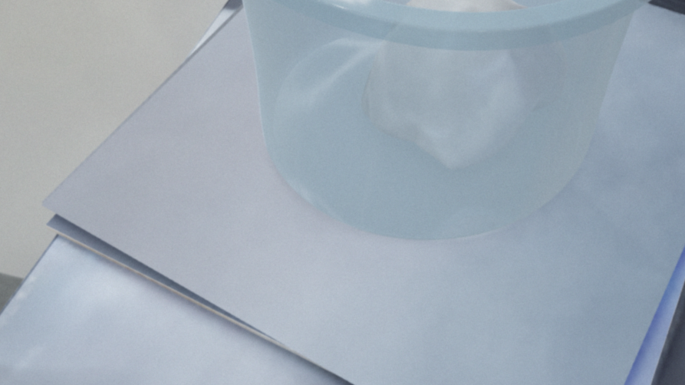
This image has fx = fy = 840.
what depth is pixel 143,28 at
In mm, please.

1650 mm

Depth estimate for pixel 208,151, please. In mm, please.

386 mm

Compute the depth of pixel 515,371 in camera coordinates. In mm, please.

312 mm

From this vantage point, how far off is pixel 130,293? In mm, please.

345 mm

